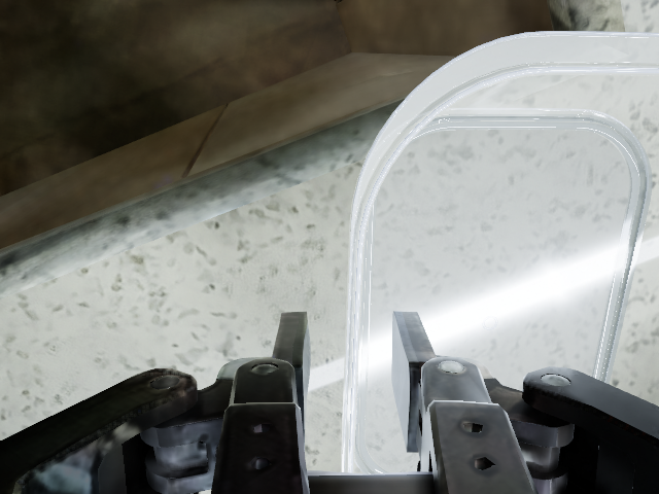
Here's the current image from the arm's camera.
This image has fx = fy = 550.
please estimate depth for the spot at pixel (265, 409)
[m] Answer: I'd estimate 0.086 meters.
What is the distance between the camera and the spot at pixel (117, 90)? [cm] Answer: Close to 96.9 centimeters.
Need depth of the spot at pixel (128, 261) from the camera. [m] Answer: I'd estimate 0.188 meters.
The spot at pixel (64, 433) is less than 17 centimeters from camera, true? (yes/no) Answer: yes
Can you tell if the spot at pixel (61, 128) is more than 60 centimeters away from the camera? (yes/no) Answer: yes
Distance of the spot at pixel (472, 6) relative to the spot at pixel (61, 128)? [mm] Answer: About 845 millimeters apart.
